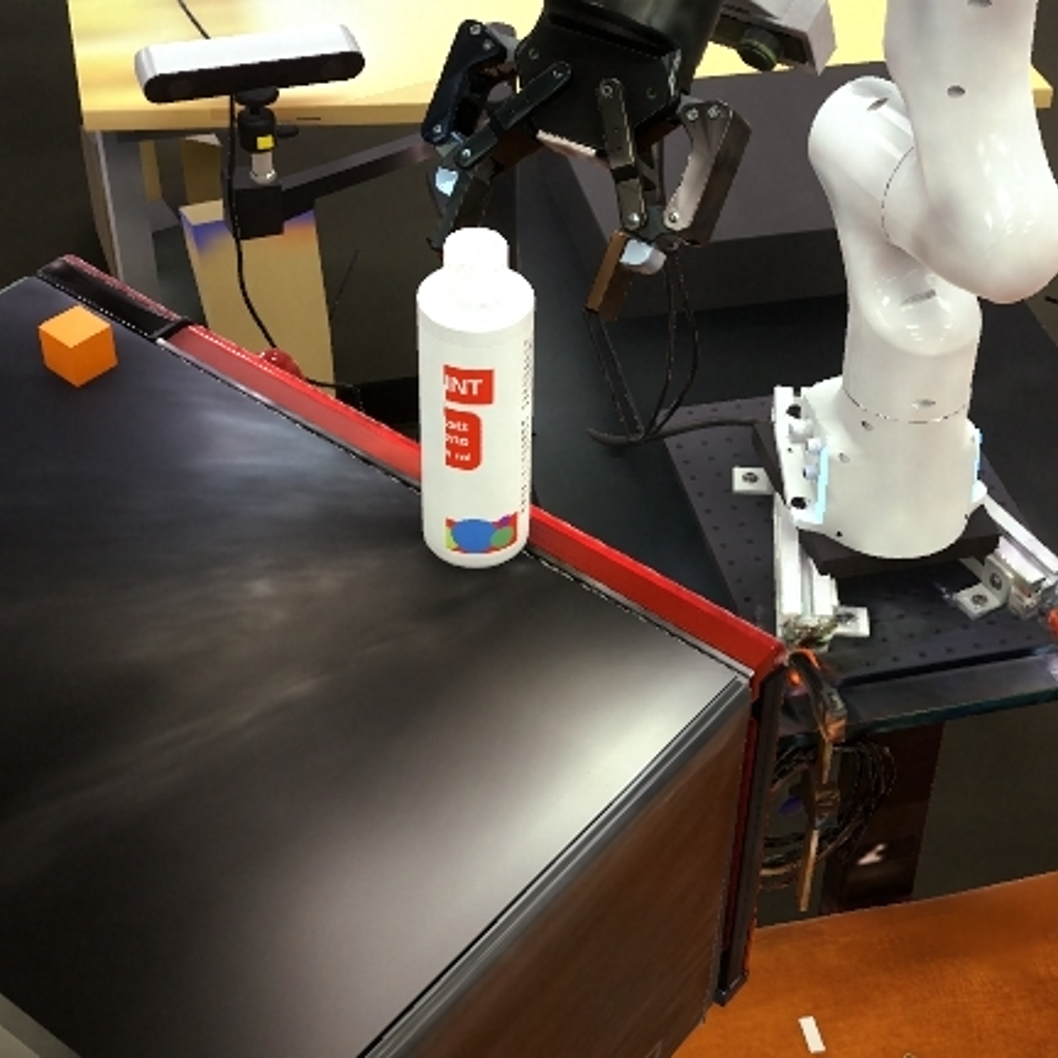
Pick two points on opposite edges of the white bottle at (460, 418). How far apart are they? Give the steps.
Physical size ≈ 4.8 cm
Endpoints: (421, 418), (531, 418)
Size in the image = 531 − 421 = 110 px
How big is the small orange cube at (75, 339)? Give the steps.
Physical size ≈ 3.5 cm
Endpoints: (62, 313), (94, 377)
Size in the image = √((94 − 62)² + (377 − 313)²) = 72 px
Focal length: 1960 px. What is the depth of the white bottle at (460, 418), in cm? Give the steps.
Distance = focal length × physical size ÷ size in the image = 1960 × 4.8 ÷ 110 = 85.5 cm
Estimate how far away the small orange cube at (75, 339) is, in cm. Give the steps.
Distance = focal length × physical size ÷ size in the image = 1960 × 3.5 ÷ 72 = 95.3 cm
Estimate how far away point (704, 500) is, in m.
1.88
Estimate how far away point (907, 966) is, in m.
1.86
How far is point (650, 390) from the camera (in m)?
2.03
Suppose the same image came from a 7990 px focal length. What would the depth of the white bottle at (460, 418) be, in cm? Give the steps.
Distance = focal length × physical size ÷ size in the image = 7990 × 4.8 ÷ 110 = 348.7 cm
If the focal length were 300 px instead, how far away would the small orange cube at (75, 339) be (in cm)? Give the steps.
Distance = focal length × physical size ÷ size in the image = 300 × 3.5 ÷ 72 = 14.6 cm
